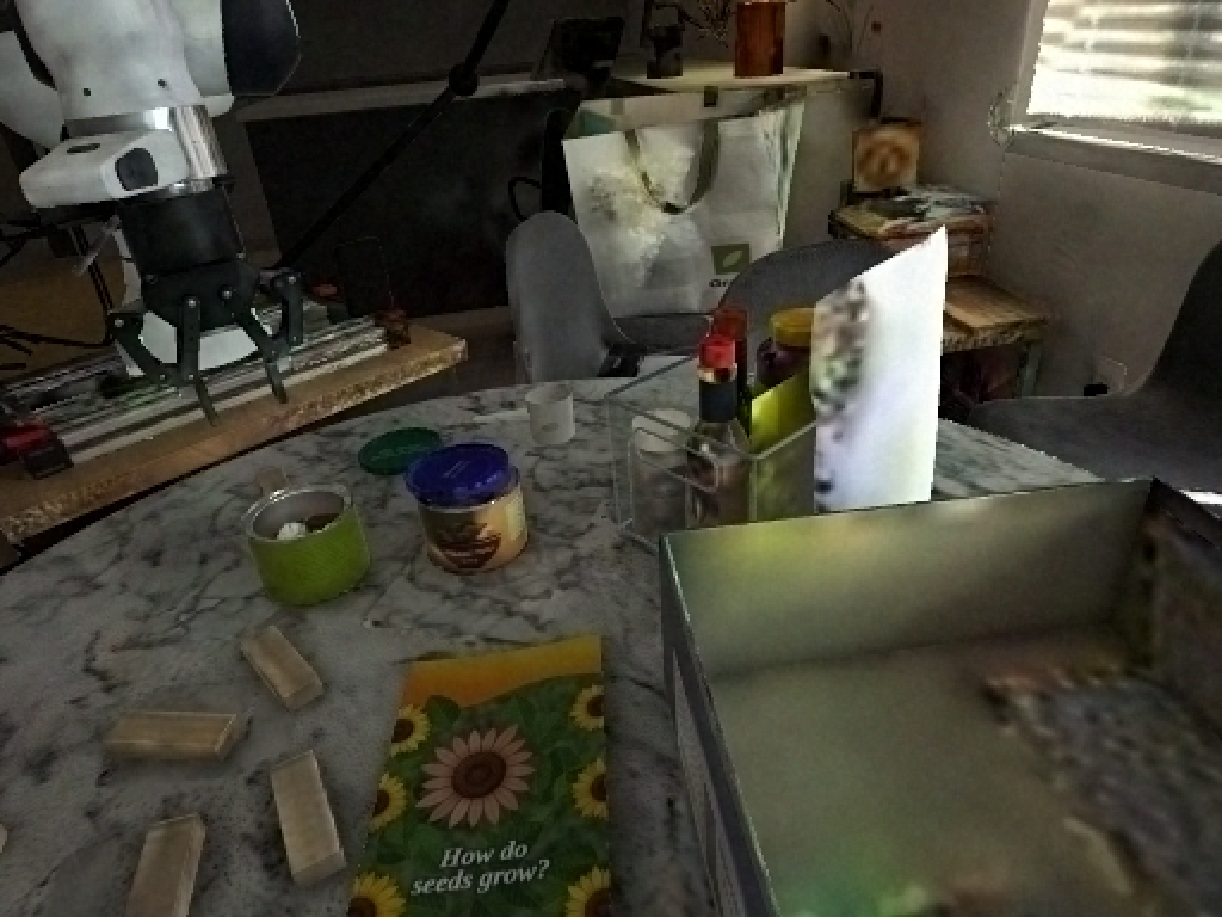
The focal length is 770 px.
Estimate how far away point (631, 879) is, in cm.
38.9
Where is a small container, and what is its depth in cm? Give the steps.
Location: (454, 536)
Edges: (424, 542), (522, 511)
Apparent size = sqrt((522 - 424)^2 + (542 - 511)^2) = 103 px
Physical size ≈ 8.2 cm
Depth = focal length * physical size / apparent size = 770 * 8.2 / 103 = 61.3 cm
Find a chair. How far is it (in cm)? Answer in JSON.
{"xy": [535, 268], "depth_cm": 145.6}
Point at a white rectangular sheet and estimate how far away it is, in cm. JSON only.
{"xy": [858, 414], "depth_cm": 51.7}
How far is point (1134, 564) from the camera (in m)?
0.48
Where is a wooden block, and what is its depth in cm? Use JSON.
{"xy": [292, 672], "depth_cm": 51.3}
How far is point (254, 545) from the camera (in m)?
0.57
